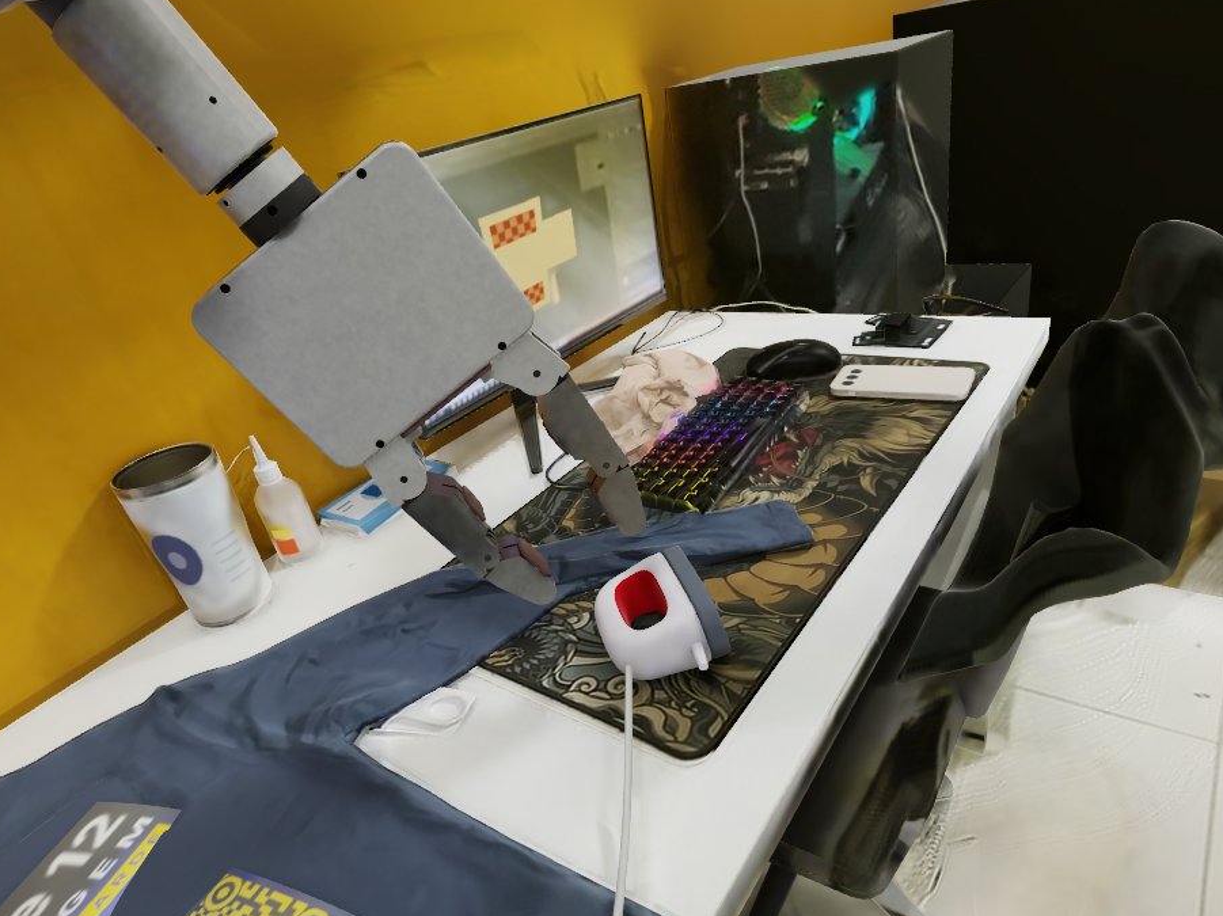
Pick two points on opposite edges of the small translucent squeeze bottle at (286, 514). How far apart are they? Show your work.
Real size ≈ 9.0 cm
Edges: (272, 484), (307, 558)
Size in the image = sqrt((307 - 272)^2 + (558 - 484)^2) = 82 px
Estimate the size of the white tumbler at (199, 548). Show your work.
Real size ≈ 18.2 cm
Edges: (156, 452), (232, 623)
Size in the image = sqrt((232 - 156)^2 + (623 - 452)^2) = 187 px
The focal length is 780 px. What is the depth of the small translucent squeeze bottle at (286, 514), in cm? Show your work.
Distance = focal length * real size / size in the image = 780 * 9.0 / 82 = 85.6 cm
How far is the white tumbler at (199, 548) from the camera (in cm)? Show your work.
Distance = focal length * real size / size in the image = 780 * 18.2 / 187 = 75.9 cm
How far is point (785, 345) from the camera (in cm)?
101.8
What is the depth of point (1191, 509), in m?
0.61
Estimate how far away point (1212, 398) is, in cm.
63.3
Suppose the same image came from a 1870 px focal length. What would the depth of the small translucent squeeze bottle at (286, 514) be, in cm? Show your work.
Distance = focal length * real size / size in the image = 1870 * 9.0 / 82 = 205.2 cm
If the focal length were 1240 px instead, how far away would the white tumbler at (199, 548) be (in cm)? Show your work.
Distance = focal length * real size / size in the image = 1240 * 18.2 / 187 = 120.7 cm
